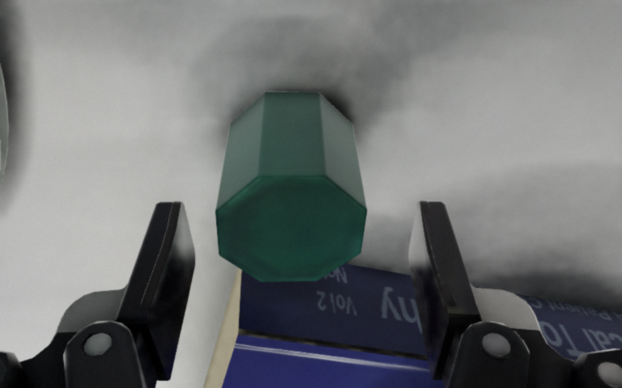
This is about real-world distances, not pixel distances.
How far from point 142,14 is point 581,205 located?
0.155 m

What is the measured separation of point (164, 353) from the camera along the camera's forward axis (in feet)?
0.373

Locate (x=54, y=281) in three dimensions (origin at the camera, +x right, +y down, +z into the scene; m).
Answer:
(-0.098, 0.034, 0.206)

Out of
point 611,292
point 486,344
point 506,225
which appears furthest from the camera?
point 611,292

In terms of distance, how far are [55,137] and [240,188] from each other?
0.073 metres

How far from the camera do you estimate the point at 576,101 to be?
16.1cm

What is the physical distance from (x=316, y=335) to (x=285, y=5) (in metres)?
0.097

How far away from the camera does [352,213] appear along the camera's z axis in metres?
0.133

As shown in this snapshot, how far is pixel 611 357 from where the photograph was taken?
9.3 cm

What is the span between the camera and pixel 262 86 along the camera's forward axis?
155mm

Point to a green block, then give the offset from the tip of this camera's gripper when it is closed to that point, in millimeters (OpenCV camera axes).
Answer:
[320,211], offset (5, -1, -9)

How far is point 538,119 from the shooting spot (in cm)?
16.4

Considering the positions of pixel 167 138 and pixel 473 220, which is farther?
pixel 473 220

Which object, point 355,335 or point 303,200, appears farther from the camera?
point 355,335

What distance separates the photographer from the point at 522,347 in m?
0.095

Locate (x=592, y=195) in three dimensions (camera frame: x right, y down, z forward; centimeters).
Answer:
(9.7, 0.0, 18.4)

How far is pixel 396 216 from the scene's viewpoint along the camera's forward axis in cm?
18.8

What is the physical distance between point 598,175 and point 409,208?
0.063m
